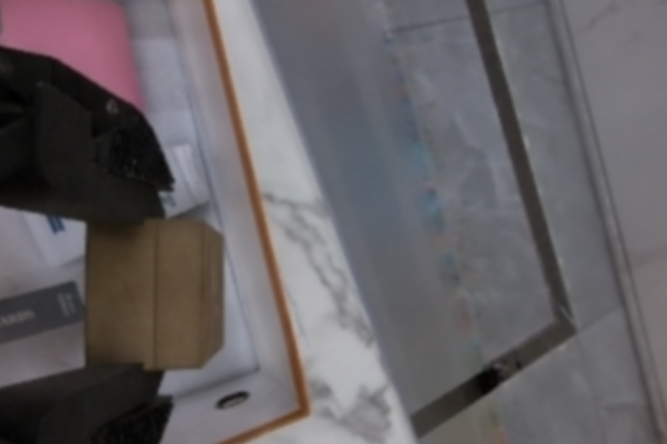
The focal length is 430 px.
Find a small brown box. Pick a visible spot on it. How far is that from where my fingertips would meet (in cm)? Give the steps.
Where the fingertips would meet: pixel (160, 292), depth ≈ 19.2 cm
Small brown box: pixel (161, 301), depth ≈ 16.2 cm
Ahead = object depth − fingertip depth = 16.2 − 19.2 = -3.0 cm
Right of the fingertips ≈ 1.2 cm
Down from the fingertips ≈ 0.2 cm
Distance = √(ahead² + right² + down²) = √((-3.0)² + 1.2² + 0.2²) = 3.2 cm
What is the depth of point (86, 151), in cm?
11.9
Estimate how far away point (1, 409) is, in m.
0.106
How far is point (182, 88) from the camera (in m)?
0.315
